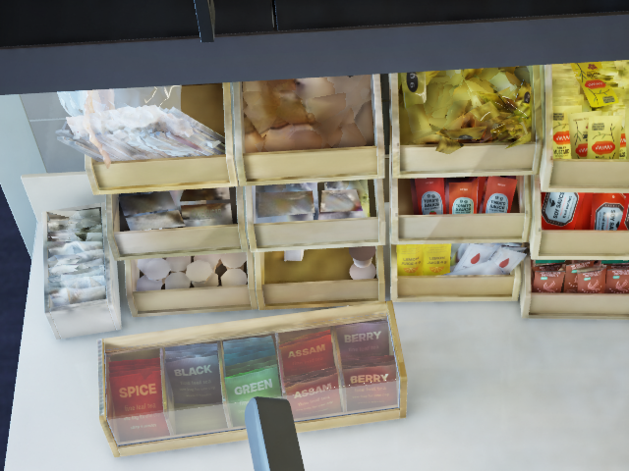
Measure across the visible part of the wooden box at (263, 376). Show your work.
Actual size ~ 35.9 cm
Endpoints: (98, 399), (403, 358)
Apparent size = sqrt((403 - 98)**2 + (399 - 358)**2) = 308 px
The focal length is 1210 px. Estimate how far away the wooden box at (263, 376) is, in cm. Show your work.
Depth = focal length * actual size / apparent size = 1210 * 35.9 / 308 = 141.0 cm
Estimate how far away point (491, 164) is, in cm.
134.8
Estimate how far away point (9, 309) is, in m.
2.64
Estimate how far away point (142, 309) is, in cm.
157.2
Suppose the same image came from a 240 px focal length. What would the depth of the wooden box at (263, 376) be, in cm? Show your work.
Depth = focal length * actual size / apparent size = 240 * 35.9 / 308 = 28.0 cm
